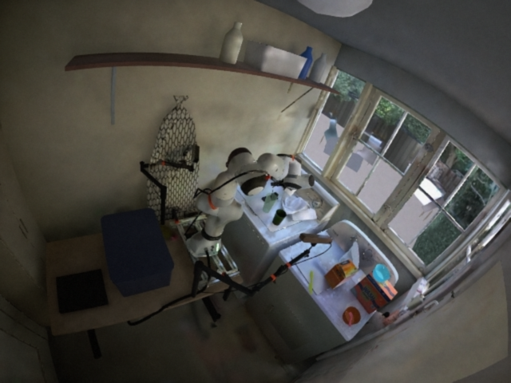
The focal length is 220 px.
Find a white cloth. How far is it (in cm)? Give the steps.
Pixel: (304, 212)
Opposite edges: (281, 206), (309, 206)
Size in the image = 309 - 281 = 28 px
True size: about 22.2 cm
Depth = focal length * true size / size in the image = 220 * 22.2 / 28 = 174.4 cm
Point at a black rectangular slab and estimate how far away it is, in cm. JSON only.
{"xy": [91, 282], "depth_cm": 90.9}
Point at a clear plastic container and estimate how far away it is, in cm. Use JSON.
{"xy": [351, 254], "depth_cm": 139.0}
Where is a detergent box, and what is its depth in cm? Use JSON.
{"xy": [367, 291], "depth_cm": 117.6}
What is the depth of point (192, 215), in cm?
153.3
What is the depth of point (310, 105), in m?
1.86
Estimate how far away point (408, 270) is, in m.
1.43
